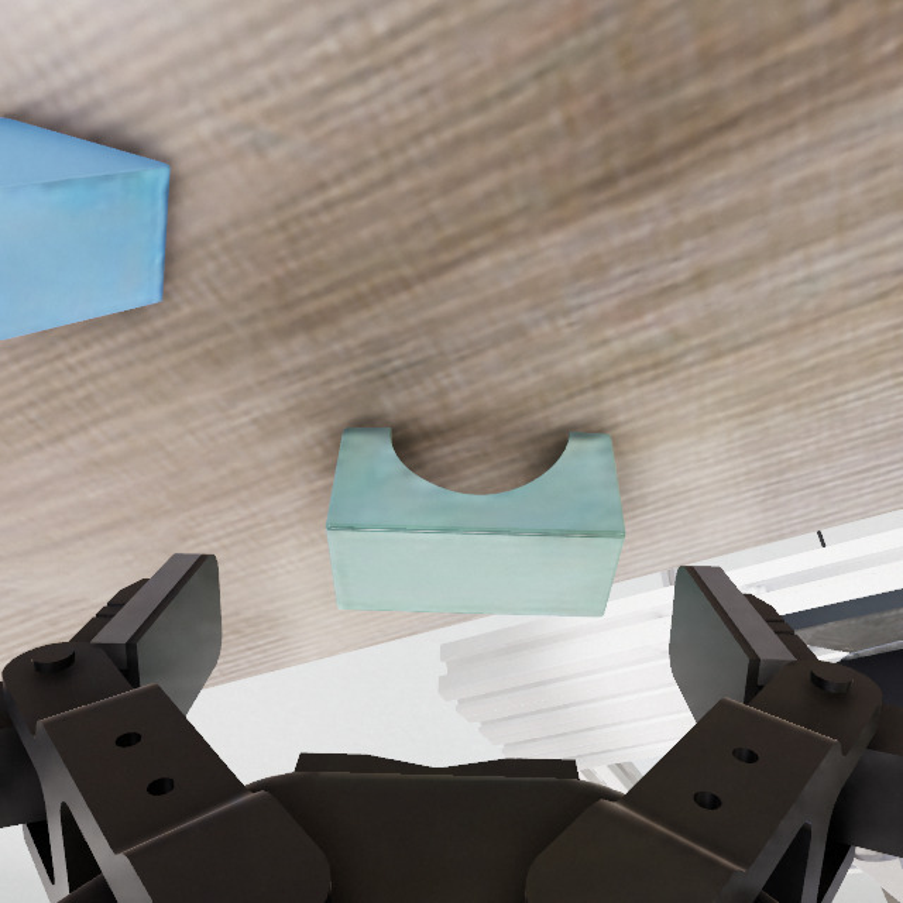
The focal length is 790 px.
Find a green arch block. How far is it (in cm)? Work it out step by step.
Location: (508, 534)
Endpoints: (327, 517), (624, 526)
Size in the image = √((624 - 327)² + (526 - 517)²) = 297 px
True size ≈ 6.0 cm
Distance from the camera = focal length · true size / size in the image = 790 · 6.0 / 297 = 16.0 cm
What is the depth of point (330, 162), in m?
0.136
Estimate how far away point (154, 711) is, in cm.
8.3
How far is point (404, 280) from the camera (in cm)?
15.2
